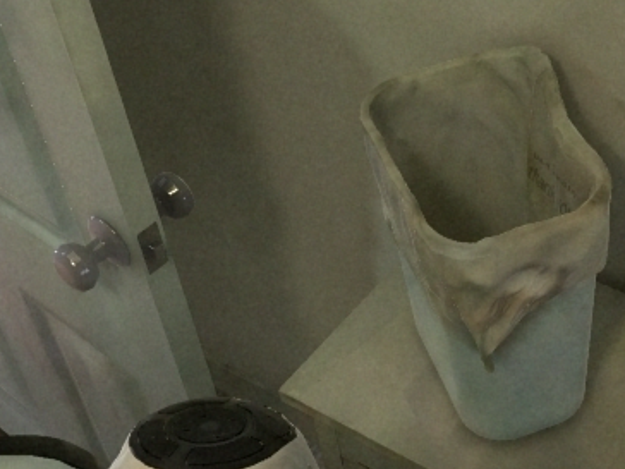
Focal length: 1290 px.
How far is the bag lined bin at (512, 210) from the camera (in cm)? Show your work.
Physical span ≈ 36.8 cm
Edge pixels: (457, 58), (563, 421)
Apparent span = √((563 - 457)² + (421 - 58)²) = 378 px
Distance from the camera = focal length × physical span / apparent span = 1290 × 36.8 / 378 = 125.6 cm
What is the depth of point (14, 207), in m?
1.48
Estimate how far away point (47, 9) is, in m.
1.09
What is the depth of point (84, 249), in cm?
126.6
